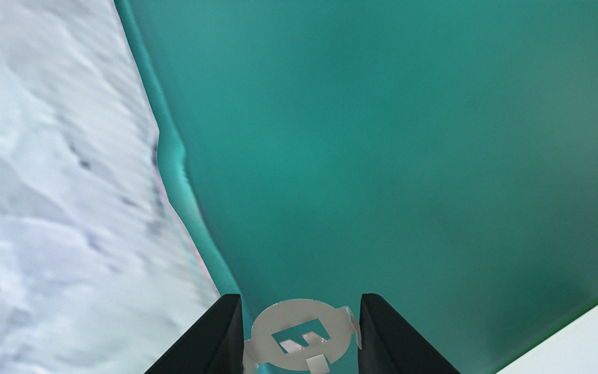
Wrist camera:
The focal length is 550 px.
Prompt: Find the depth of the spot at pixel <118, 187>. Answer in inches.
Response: It's 6 in away.

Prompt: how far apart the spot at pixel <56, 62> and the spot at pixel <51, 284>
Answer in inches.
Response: Around 2 in.

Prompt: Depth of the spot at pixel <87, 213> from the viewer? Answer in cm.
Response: Roughly 16 cm from the viewpoint.

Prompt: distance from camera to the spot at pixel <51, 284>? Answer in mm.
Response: Its depth is about 145 mm.

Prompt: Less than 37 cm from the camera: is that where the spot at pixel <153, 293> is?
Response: yep

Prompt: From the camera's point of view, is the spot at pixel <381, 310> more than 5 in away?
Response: nope

